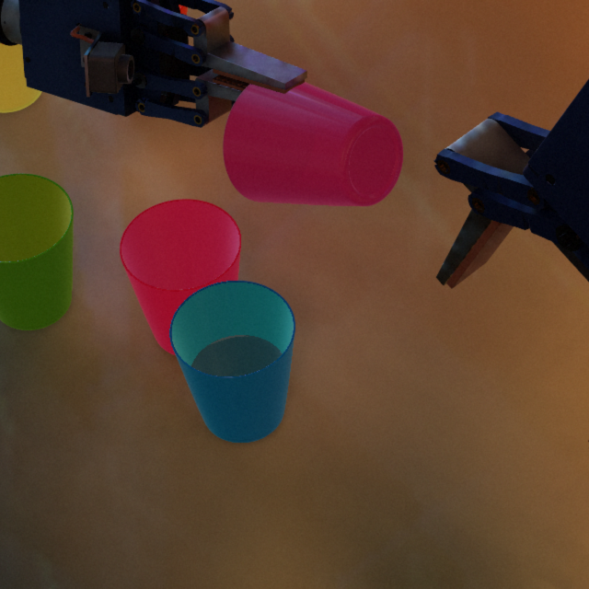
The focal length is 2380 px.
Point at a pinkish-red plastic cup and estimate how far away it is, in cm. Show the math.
Pixel: (190, 261)
Edge pixels: (139, 304), (220, 208)
Size in the image = sqrt((220 - 139)**2 + (304 - 208)**2) = 126 px
Actual size ~ 8.1 cm
Distance from the camera = focal length * actual size / size in the image = 2380 * 8.1 / 126 = 153.0 cm
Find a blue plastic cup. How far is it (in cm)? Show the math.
Pixel: (235, 382)
Edge pixels: (213, 284), (274, 429)
Size in the image = sqrt((274 - 213)**2 + (429 - 284)**2) = 157 px
Actual size ~ 10.0 cm
Distance from the camera = focal length * actual size / size in the image = 2380 * 10.0 / 157 = 151.6 cm
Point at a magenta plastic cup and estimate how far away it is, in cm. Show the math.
Pixel: (260, 136)
Edge pixels: (223, 139), (402, 148)
Size in the image = sqrt((402 - 223)**2 + (148 - 139)**2) = 179 px
Actual size ~ 10.5 cm
Distance from the camera = focal length * actual size / size in the image = 2380 * 10.5 / 179 = 139.6 cm
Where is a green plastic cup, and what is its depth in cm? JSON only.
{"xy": [23, 281], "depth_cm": 152.5}
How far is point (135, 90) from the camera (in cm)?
144.4
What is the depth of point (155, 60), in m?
1.423
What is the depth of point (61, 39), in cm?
145.1
